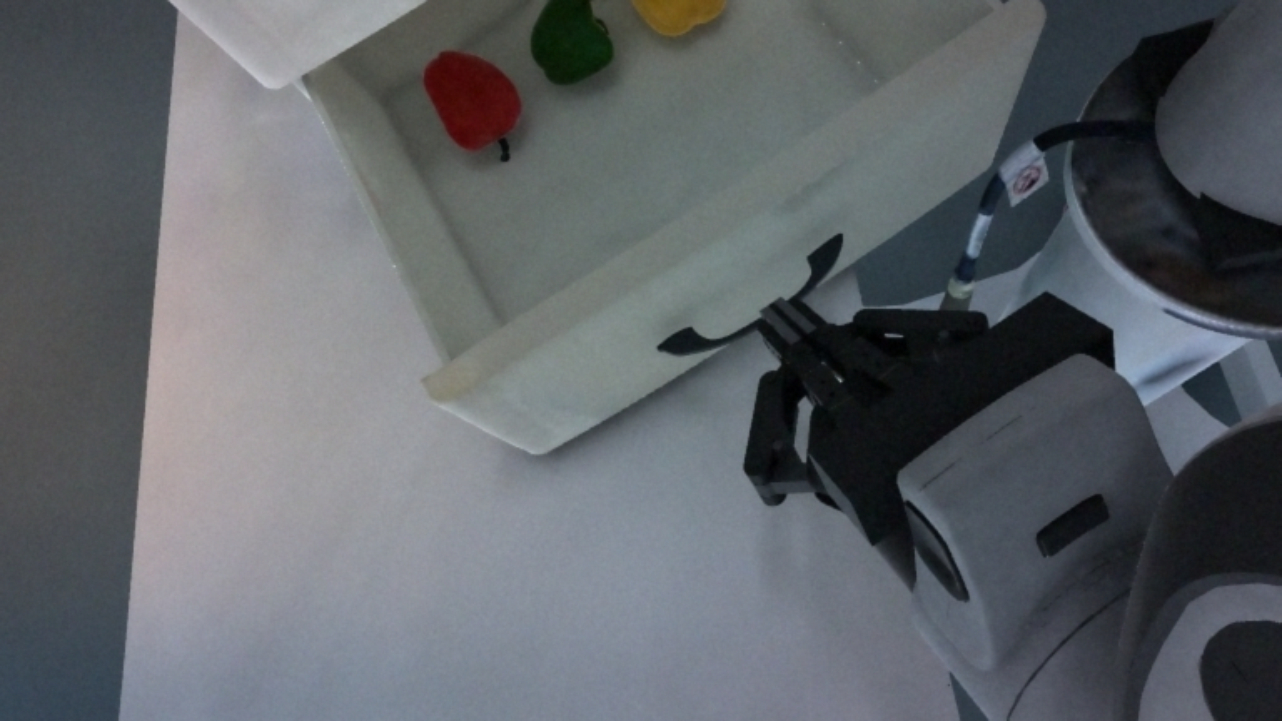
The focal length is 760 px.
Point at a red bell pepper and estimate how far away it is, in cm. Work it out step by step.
Pixel: (464, 79)
Edges: (424, 87), (518, 117)
Apparent size = √((518 - 424)² + (117 - 87)²) = 99 px
Real size ≈ 7.6 cm
Distance = focal length × real size / apparent size = 760 × 7.6 / 99 = 58.3 cm
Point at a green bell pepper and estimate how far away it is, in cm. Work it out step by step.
Pixel: (575, 44)
Edges: (530, 42), (612, 42)
Apparent size = 612 - 530 = 82 px
Real size ≈ 6.4 cm
Distance = focal length × real size / apparent size = 760 × 6.4 / 82 = 59.3 cm
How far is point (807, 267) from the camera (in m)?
0.499
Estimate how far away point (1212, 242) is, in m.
0.488
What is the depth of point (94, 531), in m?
1.525
